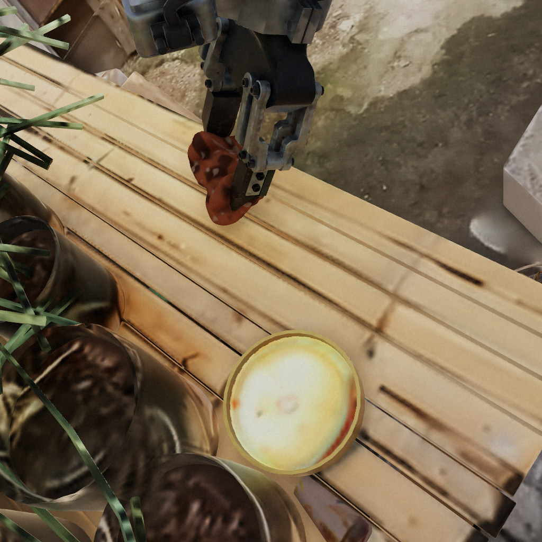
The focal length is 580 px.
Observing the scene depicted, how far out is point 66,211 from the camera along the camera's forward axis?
0.465 meters

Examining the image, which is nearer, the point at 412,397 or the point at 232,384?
the point at 412,397

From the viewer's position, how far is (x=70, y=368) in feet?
0.996

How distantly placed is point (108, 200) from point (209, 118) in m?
0.117

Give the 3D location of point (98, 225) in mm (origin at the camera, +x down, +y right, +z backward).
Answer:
(-35, -134, -447)

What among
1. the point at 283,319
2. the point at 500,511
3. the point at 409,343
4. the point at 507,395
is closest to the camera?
the point at 500,511

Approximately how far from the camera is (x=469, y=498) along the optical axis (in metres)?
0.283

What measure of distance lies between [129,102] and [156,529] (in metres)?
0.353

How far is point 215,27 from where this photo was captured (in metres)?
0.286

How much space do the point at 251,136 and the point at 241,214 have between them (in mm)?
82

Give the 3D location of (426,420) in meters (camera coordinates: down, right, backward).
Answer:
(0.079, 0.082, -0.305)

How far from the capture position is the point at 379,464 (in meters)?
0.304

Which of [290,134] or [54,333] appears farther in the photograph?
[290,134]

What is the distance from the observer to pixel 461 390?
12.04 inches

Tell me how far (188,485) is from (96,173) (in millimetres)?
285

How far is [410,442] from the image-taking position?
30.4 cm

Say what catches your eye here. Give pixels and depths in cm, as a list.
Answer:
- gold round lid (289,387): 33.5 cm
- brown stub (318,501): 29.1 cm

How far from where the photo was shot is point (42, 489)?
28.3 cm
